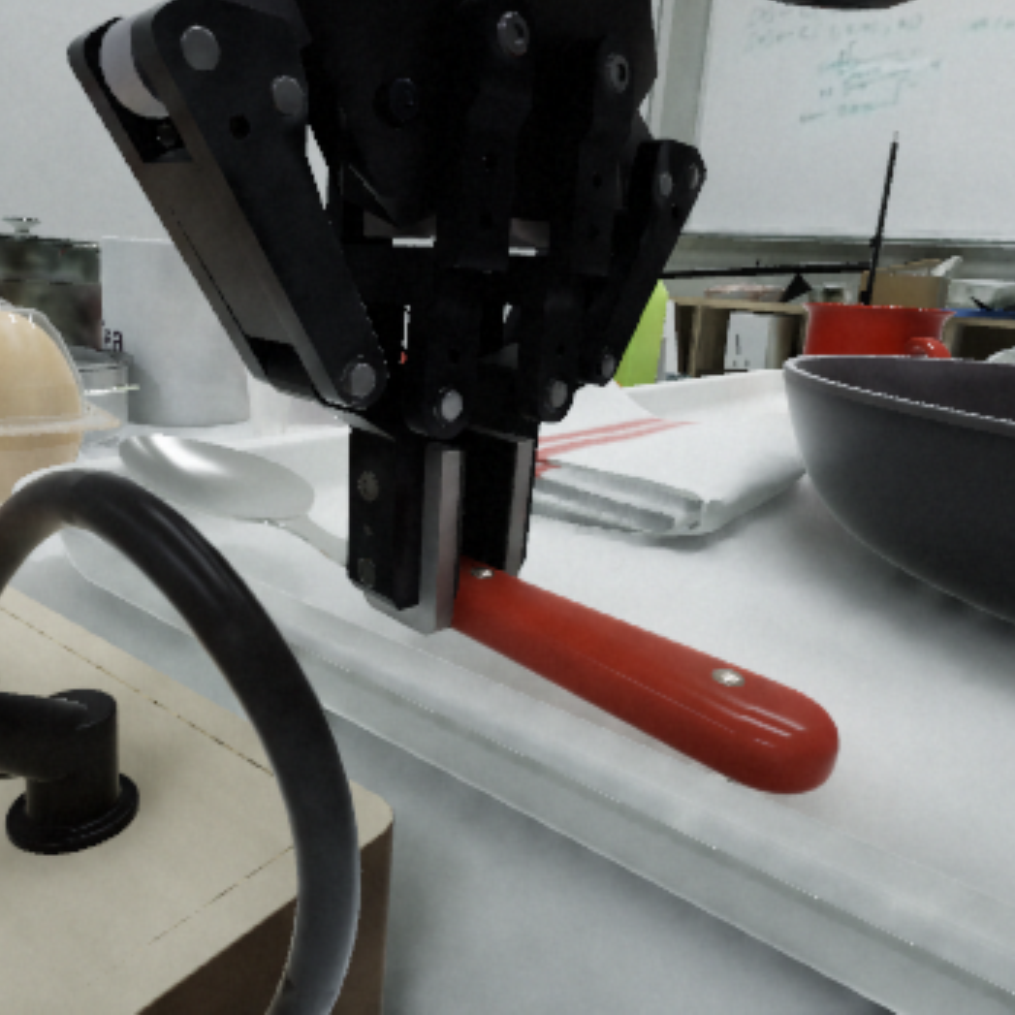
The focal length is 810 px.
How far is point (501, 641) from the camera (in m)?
0.140
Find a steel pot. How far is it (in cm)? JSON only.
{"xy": [79, 263], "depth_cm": 47.1}
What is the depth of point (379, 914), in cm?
8.9
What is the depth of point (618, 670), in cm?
12.4
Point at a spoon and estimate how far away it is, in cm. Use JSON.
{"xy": [725, 702], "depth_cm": 11.4}
